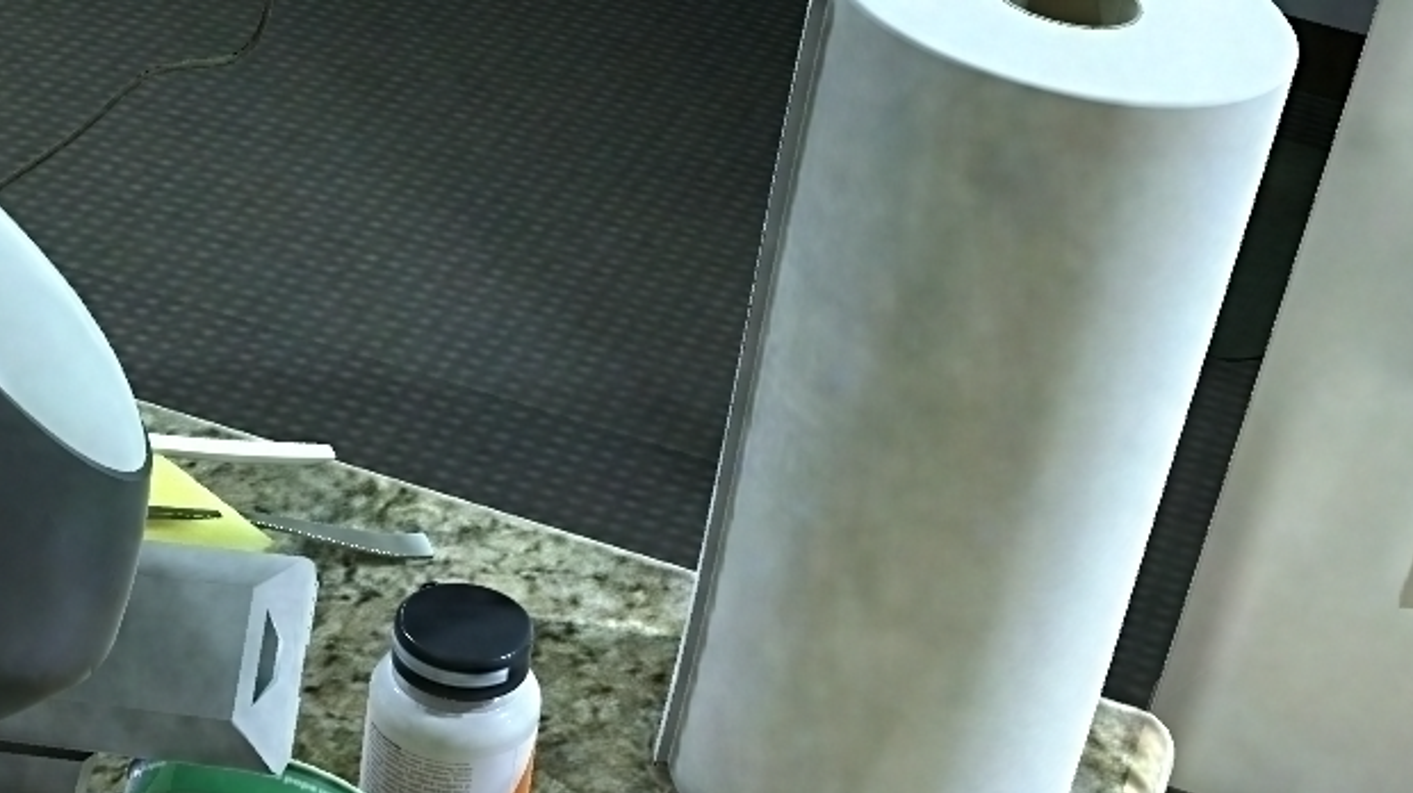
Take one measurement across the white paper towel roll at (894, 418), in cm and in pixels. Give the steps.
True size ≈ 13.1 cm
Edges: (734, 385), (1166, 474)
Apparent size = √((1166 − 734)² + (474 − 385)²) = 441 px
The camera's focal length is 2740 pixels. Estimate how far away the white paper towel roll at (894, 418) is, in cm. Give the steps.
Distance from the camera = focal length × true size ÷ apparent size = 2740 × 13.1 ÷ 441 = 81.4 cm
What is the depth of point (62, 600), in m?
0.428
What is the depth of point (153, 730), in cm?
54.4
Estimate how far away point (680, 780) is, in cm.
90.1
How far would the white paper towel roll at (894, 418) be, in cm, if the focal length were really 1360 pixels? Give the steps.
Distance from the camera = focal length × true size ÷ apparent size = 1360 × 13.1 ÷ 441 = 40.4 cm
